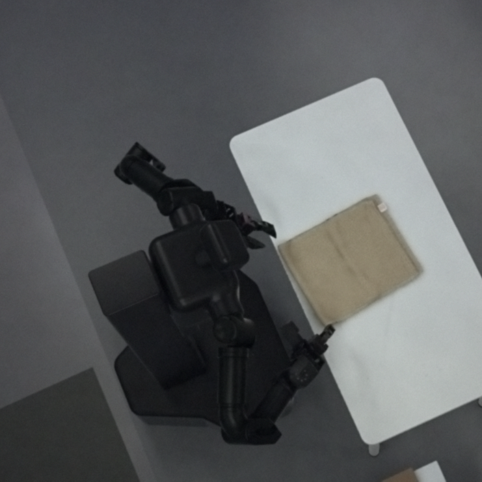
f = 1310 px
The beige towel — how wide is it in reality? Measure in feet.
1.3 feet

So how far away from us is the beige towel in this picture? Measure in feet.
14.8 feet

